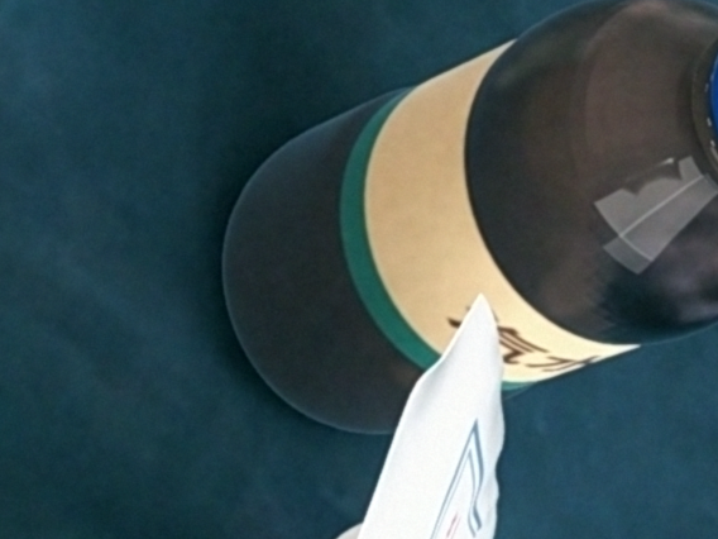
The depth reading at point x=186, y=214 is 30.5 in.
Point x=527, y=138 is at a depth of 27.0 in.
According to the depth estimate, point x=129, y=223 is 30.3 in from the camera.
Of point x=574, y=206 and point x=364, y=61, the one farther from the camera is point x=364, y=61.
